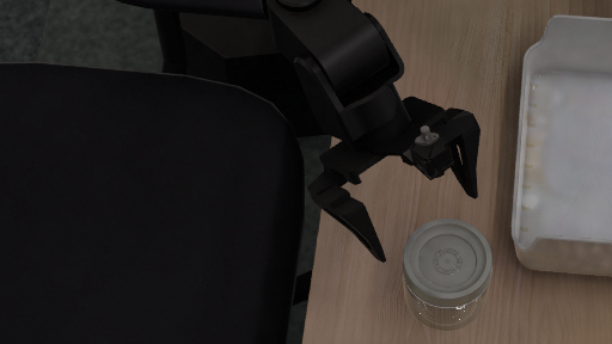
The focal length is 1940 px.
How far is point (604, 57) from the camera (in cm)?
185.8
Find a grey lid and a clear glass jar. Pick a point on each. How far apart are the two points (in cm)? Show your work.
Grey lid: pixel (450, 274), depth ≈ 170.7 cm
Clear glass jar: pixel (451, 320), depth ≈ 173.1 cm
Difference in the image plane ≈ 4.3 cm
Depth difference = 173.1 - 170.7 = 2.4 cm
Total distance = √(difference in the image plane² + depth difference²) = √(4.3² + 2.4²) = 4.9 cm
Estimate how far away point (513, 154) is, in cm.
185.0
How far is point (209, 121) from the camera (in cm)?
206.5
